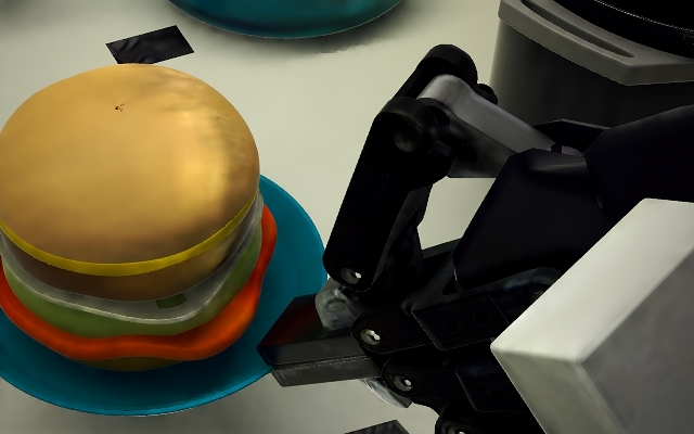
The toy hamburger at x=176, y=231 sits 39.8 cm from the camera.
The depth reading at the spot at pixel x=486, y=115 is 34.8 cm.
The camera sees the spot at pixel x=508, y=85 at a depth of 52.8 cm.
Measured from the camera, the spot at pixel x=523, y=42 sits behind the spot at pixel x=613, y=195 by 19.0 cm.
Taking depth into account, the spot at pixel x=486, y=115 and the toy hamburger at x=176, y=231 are 9.0 cm apart.
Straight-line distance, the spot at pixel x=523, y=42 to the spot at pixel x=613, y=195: 19.6 cm.
